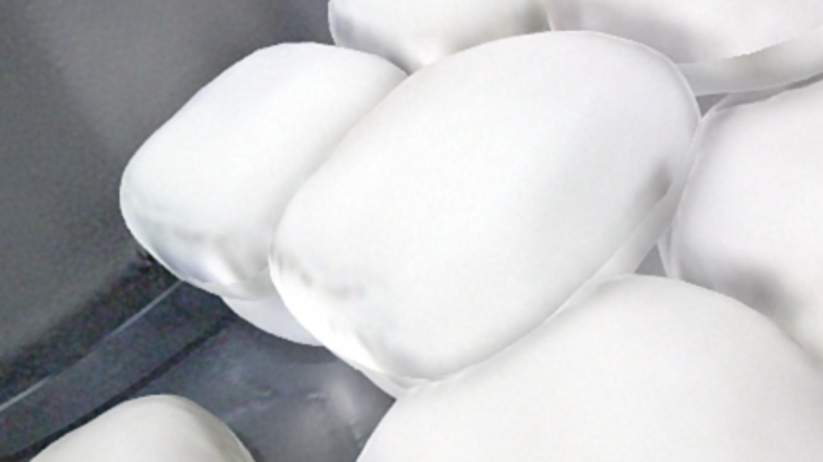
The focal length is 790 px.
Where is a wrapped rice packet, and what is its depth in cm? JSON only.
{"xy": [481, 149], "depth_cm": 16.6}
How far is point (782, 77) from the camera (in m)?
0.17
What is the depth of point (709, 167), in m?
0.17
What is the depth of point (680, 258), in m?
0.17
